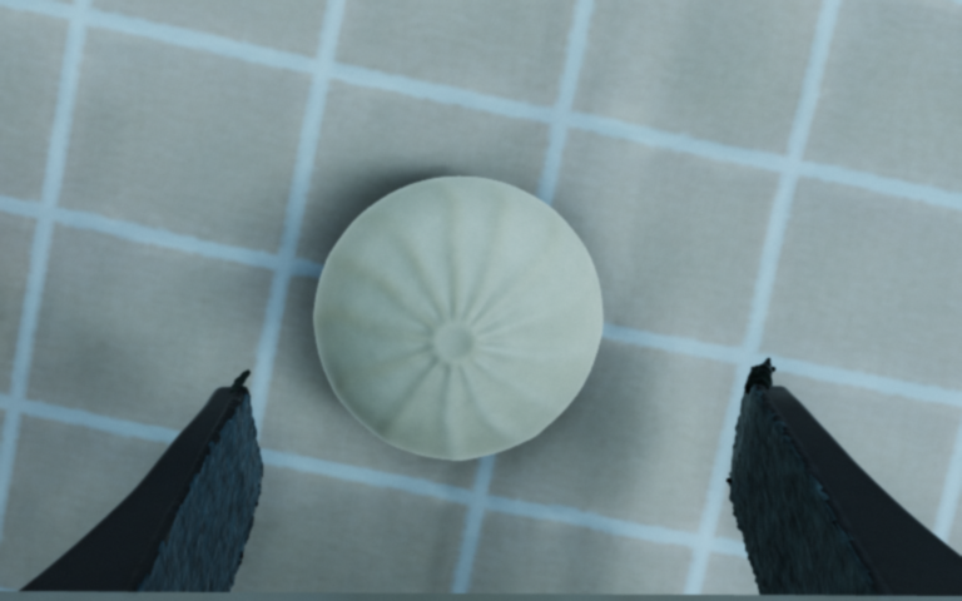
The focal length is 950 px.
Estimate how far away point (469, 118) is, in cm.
18.6
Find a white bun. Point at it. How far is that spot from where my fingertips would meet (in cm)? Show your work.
Where the fingertips would meet: at (497, 417), depth ≈ 15.9 cm
White bun: at (439, 363), depth ≈ 15.0 cm
Forward = object depth − fingertip depth = 15.0 − 15.9 = -0.9 cm
Right of the fingertips ≈ -0.9 cm
Down from the fingertips ≈ -1.0 cm
Straight-line distance = √(forward² + right² + down²) = √((-0.9)² + (-0.9)² + (-1.0)²) = 1.6 cm
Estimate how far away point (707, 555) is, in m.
0.19
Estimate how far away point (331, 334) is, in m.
0.16
